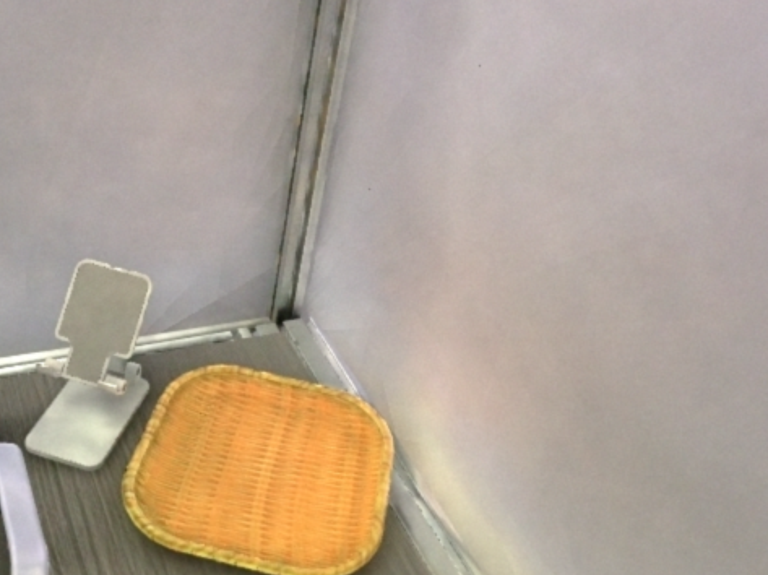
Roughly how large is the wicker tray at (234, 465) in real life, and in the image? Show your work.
Actual span ≈ 20.1 cm
Opposite edges: (138, 440), (387, 503)
Span in the image = √((387 - 138)² + (503 - 440)²) = 257 px
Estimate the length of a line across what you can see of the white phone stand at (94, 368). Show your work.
Actual span ≈ 16.0 cm
Opposite edges: (63, 462), (128, 269)
Span in the image = √((128 - 63)² + (462 - 269)²) = 204 px
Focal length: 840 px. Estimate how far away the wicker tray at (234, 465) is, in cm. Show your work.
Depth = focal length × actual span / span in the image = 840 × 20.1 / 257 = 65.7 cm
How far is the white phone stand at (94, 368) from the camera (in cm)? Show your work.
Depth = focal length × actual span / span in the image = 840 × 16.0 / 204 = 65.9 cm
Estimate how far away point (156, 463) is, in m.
0.668
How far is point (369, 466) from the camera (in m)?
0.698
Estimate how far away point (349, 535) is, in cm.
64.6
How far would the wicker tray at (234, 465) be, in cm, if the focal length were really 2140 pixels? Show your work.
Depth = focal length × actual span / span in the image = 2140 × 20.1 / 257 = 167.4 cm
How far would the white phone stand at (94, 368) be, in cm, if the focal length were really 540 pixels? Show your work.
Depth = focal length × actual span / span in the image = 540 × 16.0 / 204 = 42.4 cm
